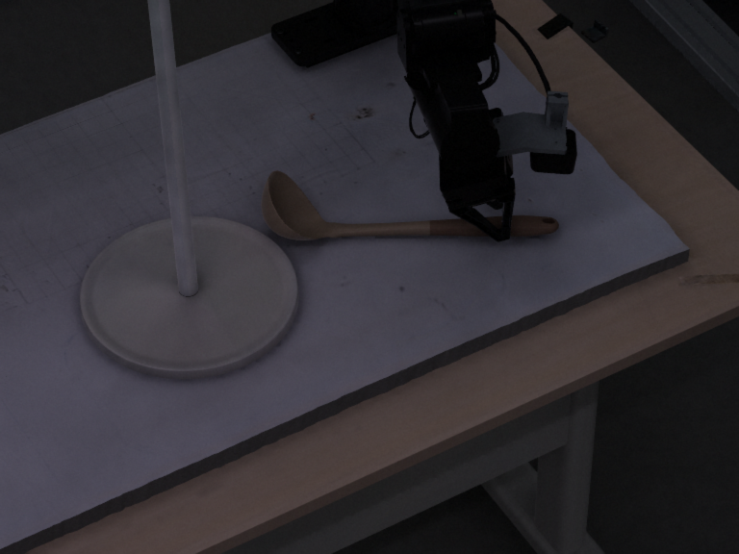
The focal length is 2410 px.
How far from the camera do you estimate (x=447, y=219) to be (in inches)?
94.18

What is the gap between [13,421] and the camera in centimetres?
222.6

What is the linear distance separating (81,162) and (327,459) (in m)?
0.47

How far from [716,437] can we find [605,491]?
0.562ft

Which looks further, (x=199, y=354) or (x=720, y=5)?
(x=720, y=5)

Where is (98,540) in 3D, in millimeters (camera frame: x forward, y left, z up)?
(2152, 242, -235)

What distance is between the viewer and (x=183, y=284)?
2.31m

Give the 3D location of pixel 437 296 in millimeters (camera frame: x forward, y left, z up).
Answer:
(2335, -66, -19)

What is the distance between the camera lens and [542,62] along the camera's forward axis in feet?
8.58

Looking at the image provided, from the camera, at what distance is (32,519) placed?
2.14m

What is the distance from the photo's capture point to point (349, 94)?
2549 millimetres

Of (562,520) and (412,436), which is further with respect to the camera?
(562,520)

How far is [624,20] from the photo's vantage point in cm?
365.0

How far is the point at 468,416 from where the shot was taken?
2252mm

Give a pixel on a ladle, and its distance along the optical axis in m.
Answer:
(282, 219), 2.401 m

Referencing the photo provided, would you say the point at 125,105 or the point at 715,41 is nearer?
the point at 125,105

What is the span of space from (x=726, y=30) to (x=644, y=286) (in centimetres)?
130.1

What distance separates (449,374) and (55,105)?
4.552 ft
